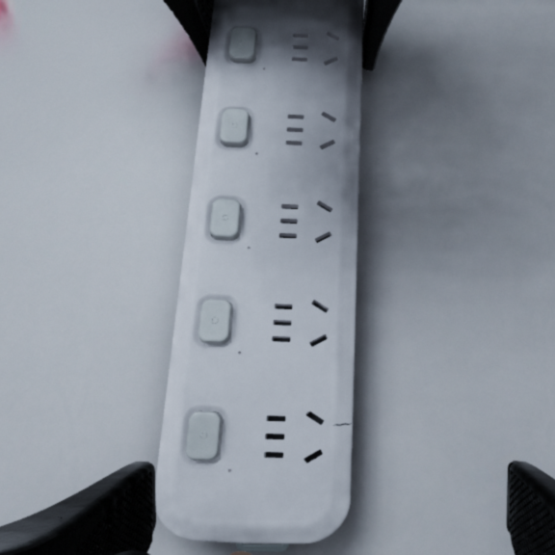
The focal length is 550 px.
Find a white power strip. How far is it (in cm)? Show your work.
Position in the image: (281, 84)
Edges: (181, 272), (356, 277)
Apparent size = sqrt((356 - 181)**2 + (277 - 272)**2) = 175 px
True size ~ 7.0 cm
Distance = focal length * true size / apparent size = 550 * 7.0 / 175 = 22.0 cm
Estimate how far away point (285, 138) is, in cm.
23.5
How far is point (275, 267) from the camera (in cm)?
21.8
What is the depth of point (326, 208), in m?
0.230
